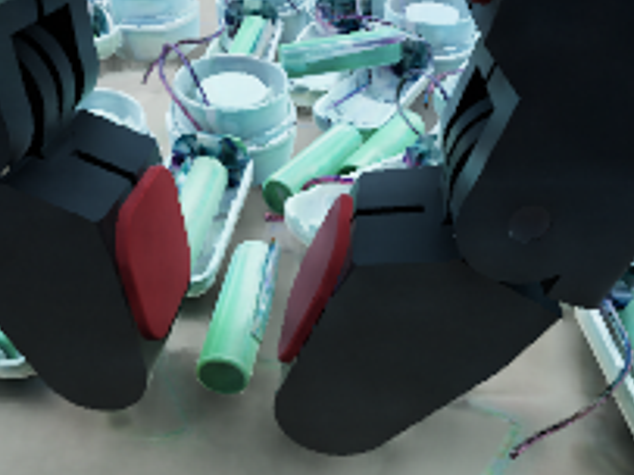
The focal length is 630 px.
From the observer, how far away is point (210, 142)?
8.25 inches

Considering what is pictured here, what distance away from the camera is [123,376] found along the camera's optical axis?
4.90 inches

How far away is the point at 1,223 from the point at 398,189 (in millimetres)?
75

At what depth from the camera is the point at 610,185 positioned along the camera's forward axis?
3.81 inches

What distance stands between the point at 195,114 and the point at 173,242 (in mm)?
94

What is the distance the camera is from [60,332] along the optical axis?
0.393 feet

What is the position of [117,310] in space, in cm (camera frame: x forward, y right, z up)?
(11.6, -3.9, -1.5)

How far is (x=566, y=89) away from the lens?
0.09 metres

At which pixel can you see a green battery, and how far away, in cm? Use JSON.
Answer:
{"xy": [217, 373], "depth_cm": 15.1}

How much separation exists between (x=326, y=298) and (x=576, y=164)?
4.4 centimetres

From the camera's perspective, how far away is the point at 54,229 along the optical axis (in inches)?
4.27

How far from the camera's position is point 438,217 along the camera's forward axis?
0.390 feet

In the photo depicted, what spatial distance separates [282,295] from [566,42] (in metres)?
0.12

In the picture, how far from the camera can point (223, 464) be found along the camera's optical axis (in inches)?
5.46

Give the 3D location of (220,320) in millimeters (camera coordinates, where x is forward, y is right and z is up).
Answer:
(159, -26, -23)
